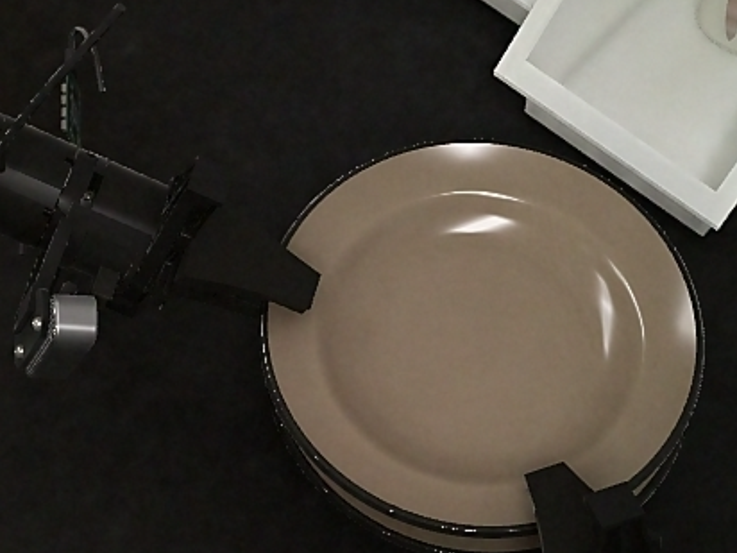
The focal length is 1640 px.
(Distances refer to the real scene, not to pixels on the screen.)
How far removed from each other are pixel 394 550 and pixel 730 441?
0.661 ft

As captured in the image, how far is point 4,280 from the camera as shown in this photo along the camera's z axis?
95.0cm

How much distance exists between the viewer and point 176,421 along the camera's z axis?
2.997ft

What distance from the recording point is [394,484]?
0.816 m

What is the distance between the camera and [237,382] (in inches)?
36.53

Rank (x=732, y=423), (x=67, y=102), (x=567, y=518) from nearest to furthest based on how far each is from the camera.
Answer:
(x=567, y=518) < (x=67, y=102) < (x=732, y=423)

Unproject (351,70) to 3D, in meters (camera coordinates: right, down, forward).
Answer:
(-0.011, -0.129, 1.037)

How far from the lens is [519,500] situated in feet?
2.675

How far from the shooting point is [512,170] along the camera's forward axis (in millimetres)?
904

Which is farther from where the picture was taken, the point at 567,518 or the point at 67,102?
the point at 67,102

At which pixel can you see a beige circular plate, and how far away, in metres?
[415, 353], 0.874 metres

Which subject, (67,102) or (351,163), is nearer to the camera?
(67,102)

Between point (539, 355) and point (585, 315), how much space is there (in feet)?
0.112

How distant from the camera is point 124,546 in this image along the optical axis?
34.49 inches

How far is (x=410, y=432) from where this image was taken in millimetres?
849

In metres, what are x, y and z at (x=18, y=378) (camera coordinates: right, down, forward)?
(-0.198, 0.058, 0.920)

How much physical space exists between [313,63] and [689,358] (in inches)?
12.82

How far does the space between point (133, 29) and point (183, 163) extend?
0.107 metres
